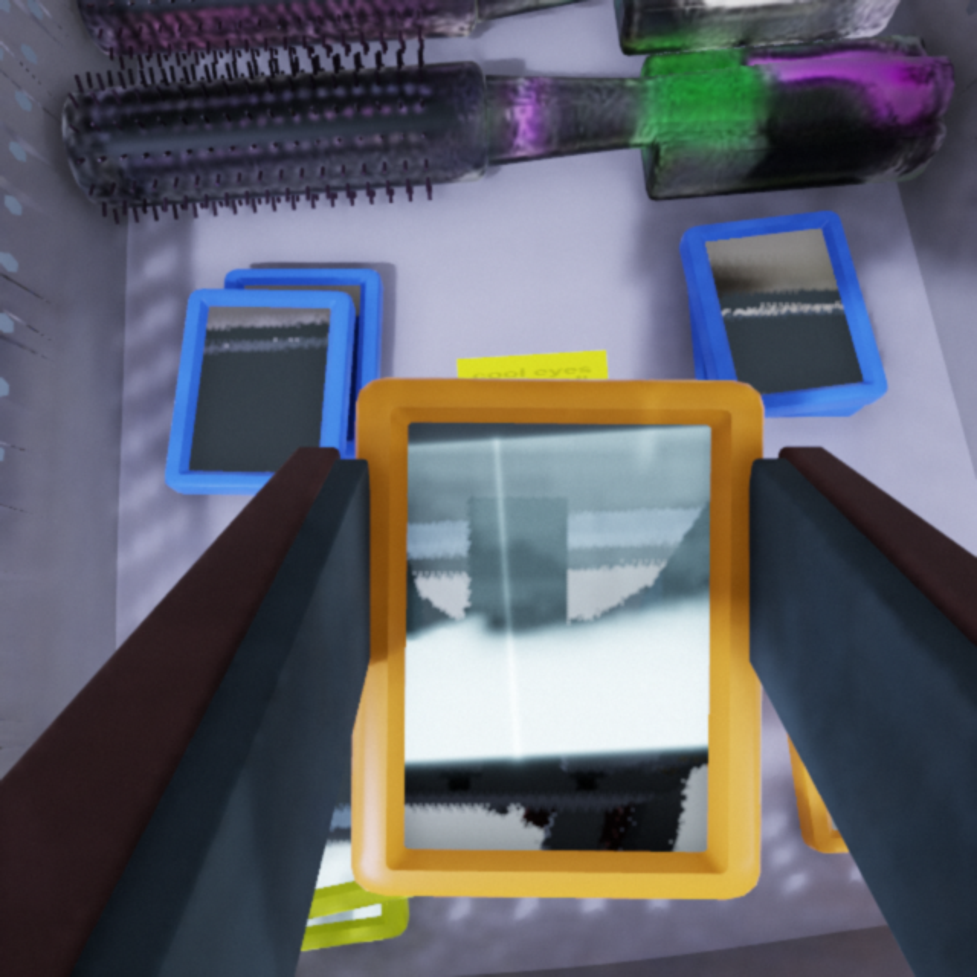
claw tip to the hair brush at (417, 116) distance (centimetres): 15.4
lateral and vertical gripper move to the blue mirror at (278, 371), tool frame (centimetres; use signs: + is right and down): (-5.9, 1.1)
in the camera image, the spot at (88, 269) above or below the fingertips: above
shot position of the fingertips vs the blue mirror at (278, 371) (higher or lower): lower
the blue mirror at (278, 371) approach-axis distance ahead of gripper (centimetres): 11.6
